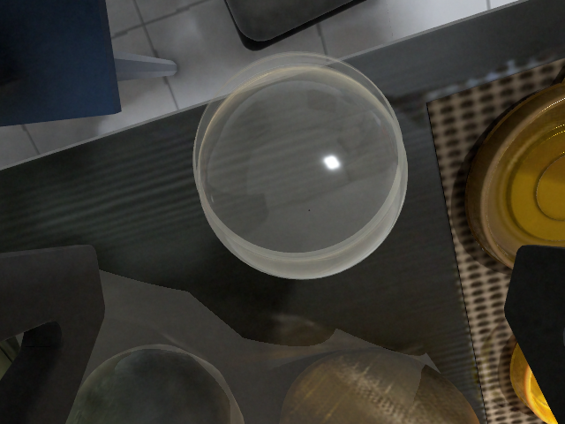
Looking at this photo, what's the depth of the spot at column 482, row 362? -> I'd say 17.2 centimeters.
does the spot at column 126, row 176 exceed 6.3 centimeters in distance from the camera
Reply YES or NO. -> YES
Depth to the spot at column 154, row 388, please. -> Roughly 12.3 centimeters from the viewpoint.
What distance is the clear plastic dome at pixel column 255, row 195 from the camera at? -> Around 9.7 centimeters.
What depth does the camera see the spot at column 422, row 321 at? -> Roughly 16.5 centimeters.
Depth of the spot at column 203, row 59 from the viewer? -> About 77.2 centimeters.
